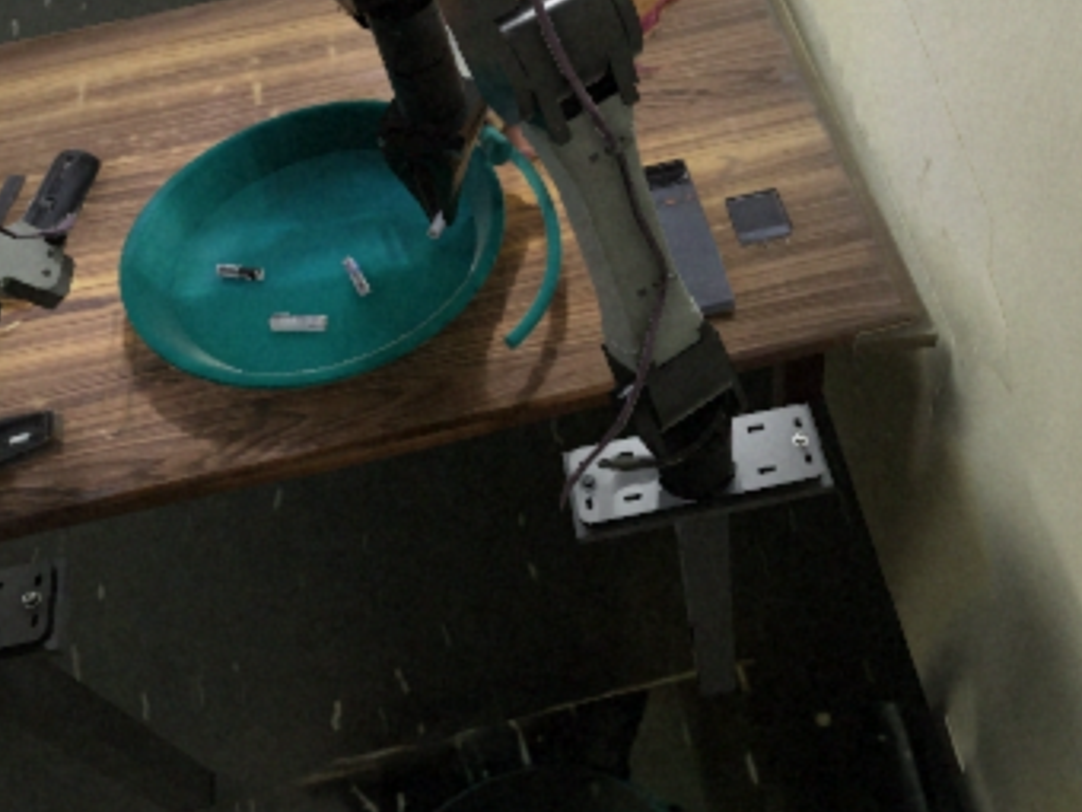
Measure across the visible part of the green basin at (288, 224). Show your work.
True span ≈ 40.3 cm
Opposite edges: (118, 282), (553, 201)
Span in pixels = sqrt((553 - 118)^2 + (282 - 201)^2) = 442 px
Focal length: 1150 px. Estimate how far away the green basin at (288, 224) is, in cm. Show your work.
Depth = focal length * true span / span in pixels = 1150 * 40.3 / 442 = 104.9 cm
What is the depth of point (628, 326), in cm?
78.5
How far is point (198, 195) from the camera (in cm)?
113.1
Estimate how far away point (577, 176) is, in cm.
70.8
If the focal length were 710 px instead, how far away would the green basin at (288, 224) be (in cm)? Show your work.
Depth = focal length * true span / span in pixels = 710 * 40.3 / 442 = 64.7 cm
